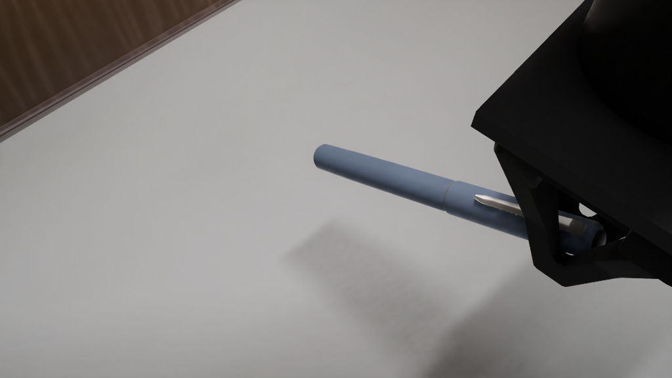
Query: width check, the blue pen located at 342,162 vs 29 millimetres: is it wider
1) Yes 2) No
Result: 2
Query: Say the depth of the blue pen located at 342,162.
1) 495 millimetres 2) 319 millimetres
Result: 2
